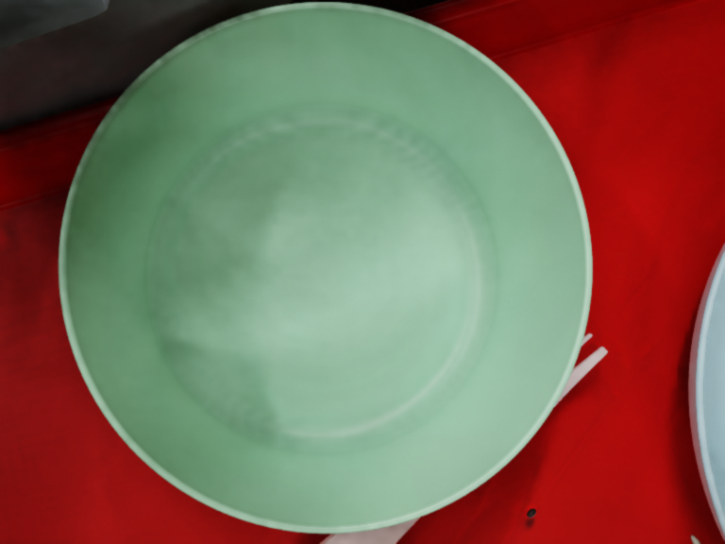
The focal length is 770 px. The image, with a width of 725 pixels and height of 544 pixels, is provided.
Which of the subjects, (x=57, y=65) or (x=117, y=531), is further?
(x=117, y=531)

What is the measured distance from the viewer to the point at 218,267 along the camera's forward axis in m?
0.213

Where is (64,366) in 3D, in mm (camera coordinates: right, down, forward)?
(-81, 26, 210)

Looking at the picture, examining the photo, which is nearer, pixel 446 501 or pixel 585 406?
pixel 446 501

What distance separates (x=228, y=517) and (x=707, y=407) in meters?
0.140

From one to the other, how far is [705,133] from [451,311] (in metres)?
0.098

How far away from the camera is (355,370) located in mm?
215

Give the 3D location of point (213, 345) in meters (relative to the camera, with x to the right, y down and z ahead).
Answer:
(-0.041, 0.020, 0.211)

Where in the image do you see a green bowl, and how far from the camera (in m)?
(291, 166), 0.218 m

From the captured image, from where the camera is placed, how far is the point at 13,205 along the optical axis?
213mm

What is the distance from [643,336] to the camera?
22.7 centimetres

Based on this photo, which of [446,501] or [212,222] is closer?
[446,501]

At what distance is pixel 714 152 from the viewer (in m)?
0.235

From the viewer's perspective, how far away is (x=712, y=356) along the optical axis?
22.5 cm

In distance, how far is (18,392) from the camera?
0.208m

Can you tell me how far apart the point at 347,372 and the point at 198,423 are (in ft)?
0.144

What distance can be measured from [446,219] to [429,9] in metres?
0.059

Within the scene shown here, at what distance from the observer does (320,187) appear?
0.218 meters
